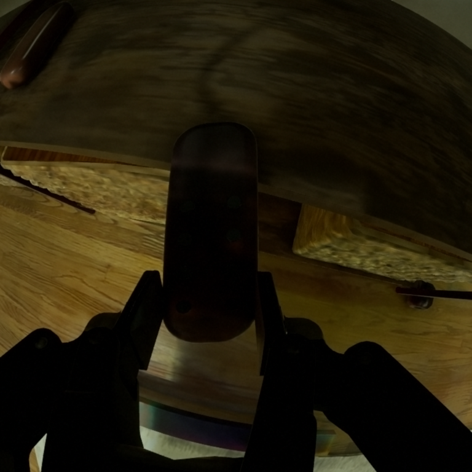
How far ahead of the fingertips, along the gripper's axis, is the glasses case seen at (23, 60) (cm)? Reply in plain English.
Looking down the gripper's axis, the fingertips are behind the glasses case by 9.7 cm.

sideways move needed to align with the glasses case (cm)? Reply in plain English.
The off-center distance of the glasses case from the gripper centerline is 19.6 cm to the left.

Teleop check: in the wrist view, should I jog up or down to line up with the glasses case, and how far (cm)? Reply in plain English.
The gripper's vertical error to the glasses case, expressed in its own frame, is 17.0 cm up.

